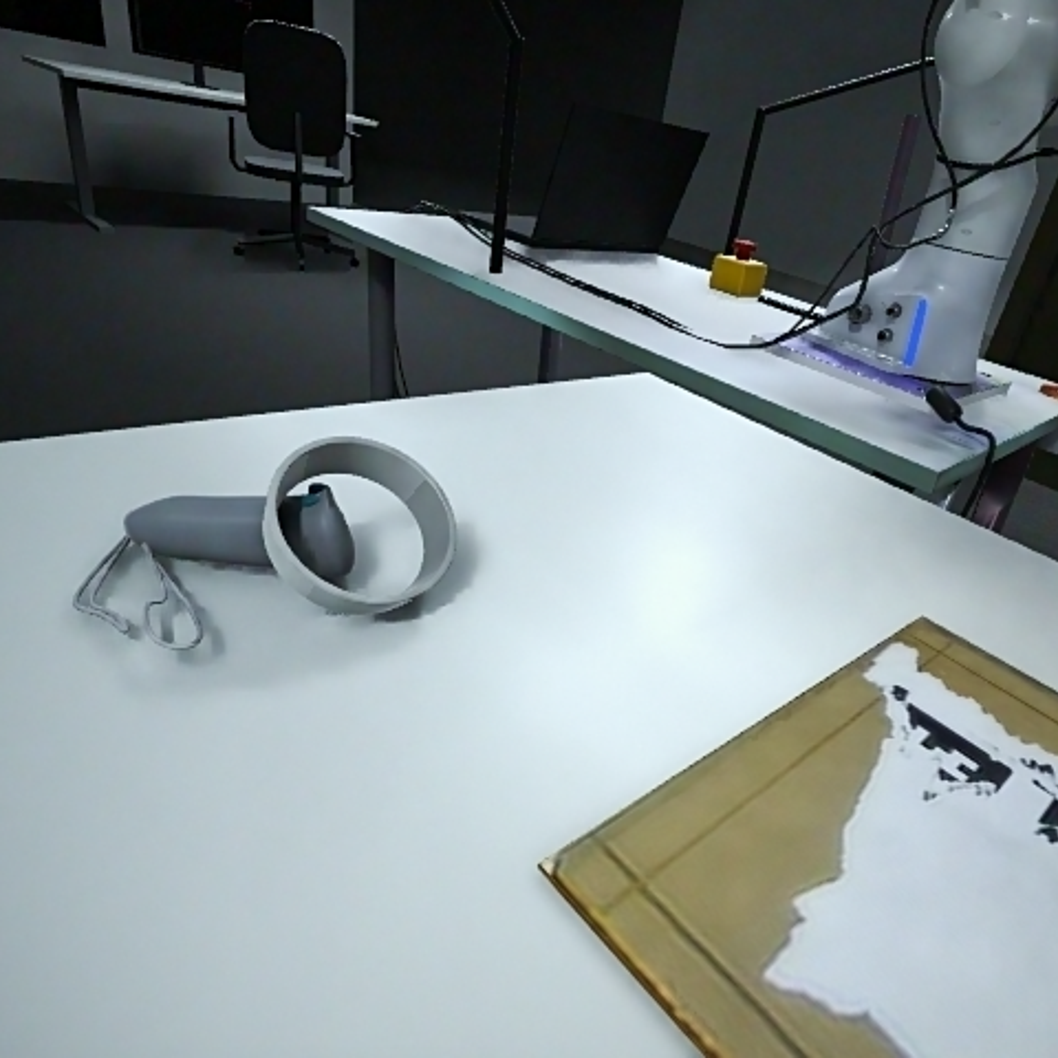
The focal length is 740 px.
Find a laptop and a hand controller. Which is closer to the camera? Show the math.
Laptop: pixel (629, 210), depth ~ 139.6 cm
Hand controller: pixel (298, 547), depth ~ 35.4 cm
Depths: 35.4 < 139.6
Closer: hand controller
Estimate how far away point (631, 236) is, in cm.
145.1
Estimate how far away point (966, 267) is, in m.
0.828
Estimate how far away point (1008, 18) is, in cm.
68.4
